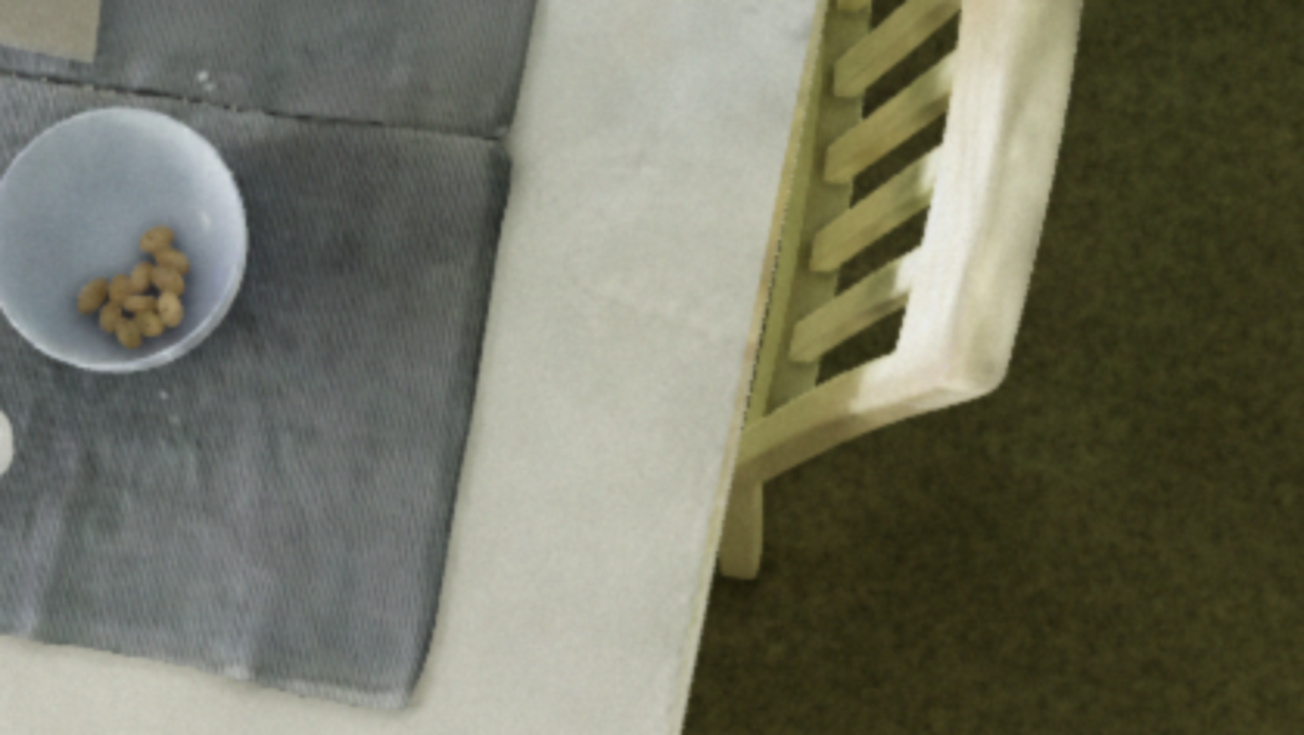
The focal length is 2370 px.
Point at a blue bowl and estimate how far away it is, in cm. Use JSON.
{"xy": [38, 260], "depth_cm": 138.9}
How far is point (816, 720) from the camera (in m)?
2.056
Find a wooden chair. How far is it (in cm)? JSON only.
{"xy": [978, 244], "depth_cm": 121.1}
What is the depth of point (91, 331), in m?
1.391
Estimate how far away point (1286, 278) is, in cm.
203.6
